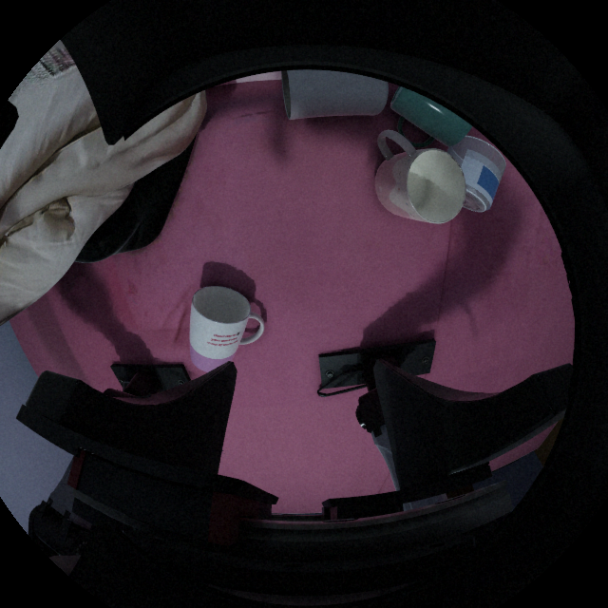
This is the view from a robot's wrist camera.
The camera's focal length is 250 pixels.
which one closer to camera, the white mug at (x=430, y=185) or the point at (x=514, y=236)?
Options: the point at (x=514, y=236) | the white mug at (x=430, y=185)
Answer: the white mug at (x=430, y=185)
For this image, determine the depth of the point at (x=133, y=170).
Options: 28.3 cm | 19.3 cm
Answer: 19.3 cm
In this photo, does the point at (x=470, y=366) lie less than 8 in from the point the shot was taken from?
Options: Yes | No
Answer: No
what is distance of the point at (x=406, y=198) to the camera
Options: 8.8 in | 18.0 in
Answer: 8.8 in
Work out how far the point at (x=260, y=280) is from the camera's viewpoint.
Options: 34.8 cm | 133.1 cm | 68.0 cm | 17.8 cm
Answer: 34.8 cm
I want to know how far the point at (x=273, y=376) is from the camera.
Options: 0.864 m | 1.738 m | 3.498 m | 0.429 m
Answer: 0.429 m
